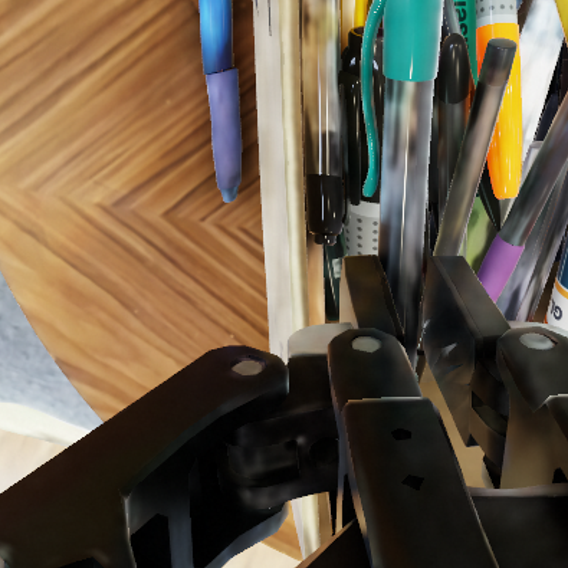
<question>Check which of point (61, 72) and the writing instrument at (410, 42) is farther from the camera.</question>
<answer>I think point (61, 72).</answer>
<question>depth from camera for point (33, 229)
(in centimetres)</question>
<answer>Somewhere near 29.5 centimetres.</answer>
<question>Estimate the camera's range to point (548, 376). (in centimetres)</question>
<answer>Around 11.6 centimetres.</answer>
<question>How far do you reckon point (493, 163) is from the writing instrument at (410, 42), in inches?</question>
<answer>About 4.2 inches apart.</answer>
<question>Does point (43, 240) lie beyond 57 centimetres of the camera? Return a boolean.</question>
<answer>false</answer>
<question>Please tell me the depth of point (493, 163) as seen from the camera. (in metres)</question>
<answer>That's 0.241 metres.</answer>
